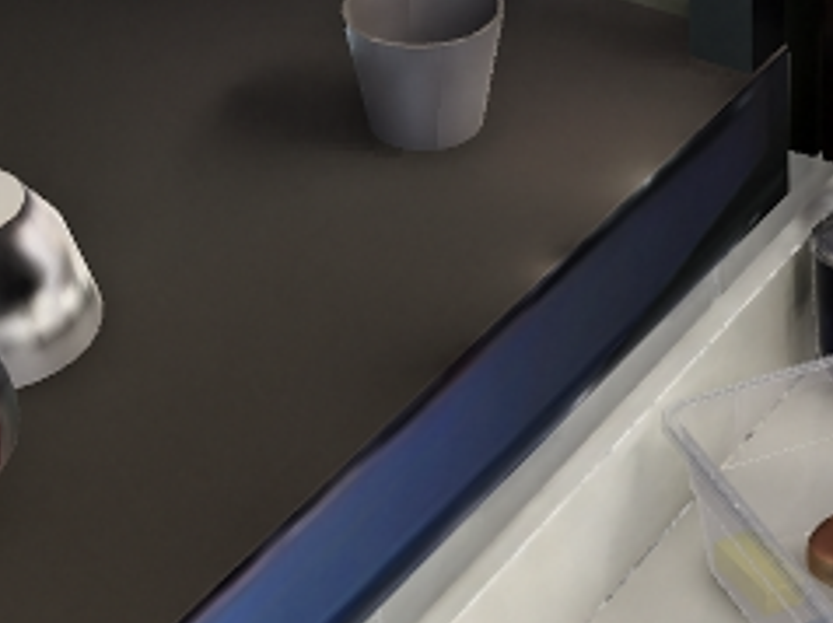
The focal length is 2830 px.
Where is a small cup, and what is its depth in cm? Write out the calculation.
Pixel: (435, 22)
Endpoints: (353, 59), (492, 59)
Size in pixels = 492 - 353 = 139 px
True size ≈ 4.7 cm
Distance from the camera = focal length * true size / size in pixels = 2830 * 4.7 / 139 = 95.7 cm
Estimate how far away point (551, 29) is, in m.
1.050
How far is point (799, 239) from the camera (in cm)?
189.8
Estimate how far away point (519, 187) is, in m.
0.963
